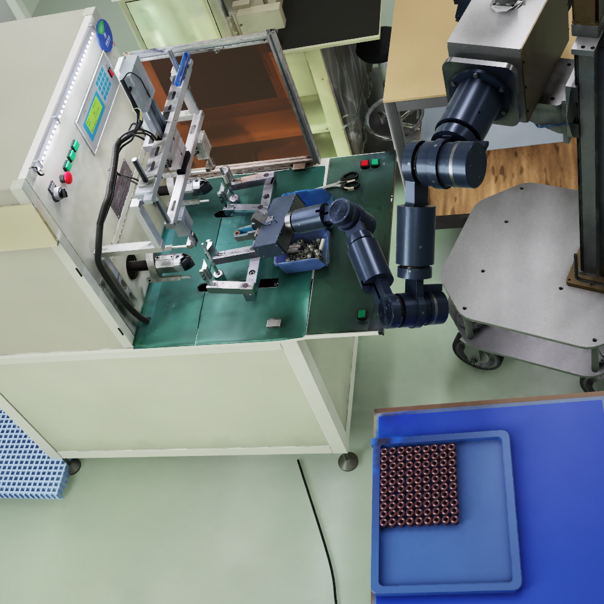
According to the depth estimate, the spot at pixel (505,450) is 1.93 m from the camera.
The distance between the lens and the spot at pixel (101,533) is 2.88 m.
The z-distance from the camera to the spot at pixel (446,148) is 1.81 m.
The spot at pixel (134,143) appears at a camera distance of 2.44 m.
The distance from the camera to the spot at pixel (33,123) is 2.03 m.
